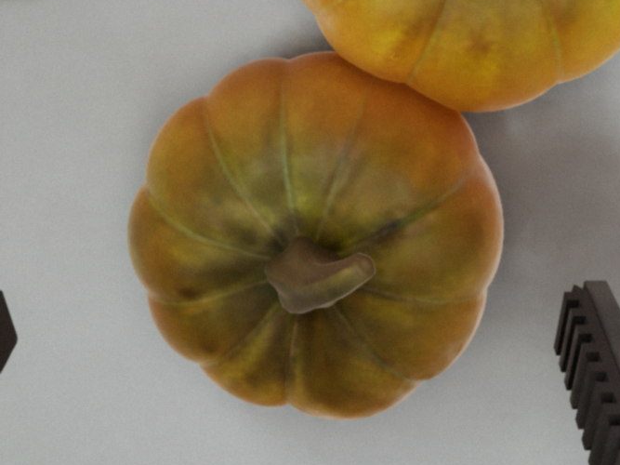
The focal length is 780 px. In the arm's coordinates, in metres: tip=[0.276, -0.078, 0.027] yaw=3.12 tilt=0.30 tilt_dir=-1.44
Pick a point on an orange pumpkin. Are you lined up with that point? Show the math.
Orange pumpkin: at (321, 299)
Spot straight below the gripper: (295, 286)
Offset right in the image ≈ 0.005 m
Offset up in the image ≈ -0.001 m
Image right, in the arm's axes = (cos(yaw), sin(yaw)) = (cos(3.12), sin(3.12)) = (-1.000, 0.022)
Image up, in the arm's axes = (-sin(yaw), cos(yaw)) = (-0.022, -1.000)
Move = offset right × image right + offset up × image up = 0.005 × (-1.000, 0.022) + (-0.001) × (-0.022, -1.000) = (-0.005, 0.001) m
New position = tip + move = (0.276, -0.078) + (-0.005, 0.001) = (0.271, -0.077) m
Distance to move = √((-0.005)² + 0.001²) = 0.005 m
Lined up (within 0.02 m)? 0.005 < 0.02, so yes
